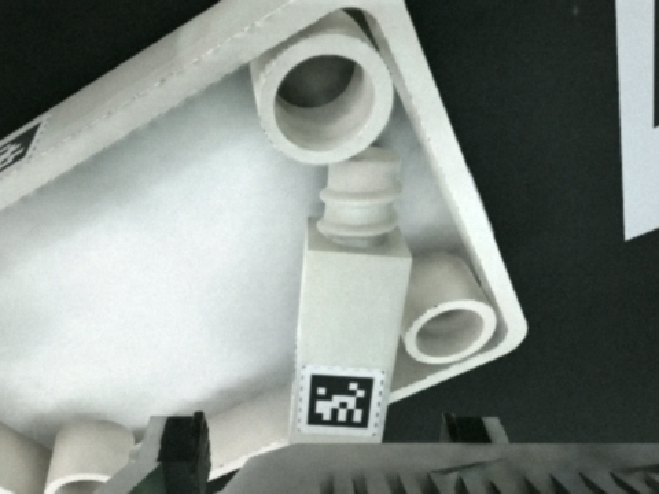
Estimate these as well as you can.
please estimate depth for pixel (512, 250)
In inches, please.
8.6 inches
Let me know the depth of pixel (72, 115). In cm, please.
13.3 centimetres
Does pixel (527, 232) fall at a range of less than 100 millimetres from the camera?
No
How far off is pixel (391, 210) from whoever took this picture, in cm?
16.2 centimetres
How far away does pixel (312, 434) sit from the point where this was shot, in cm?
17.8 centimetres
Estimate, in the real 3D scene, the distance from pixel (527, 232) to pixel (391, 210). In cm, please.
7.7 centimetres
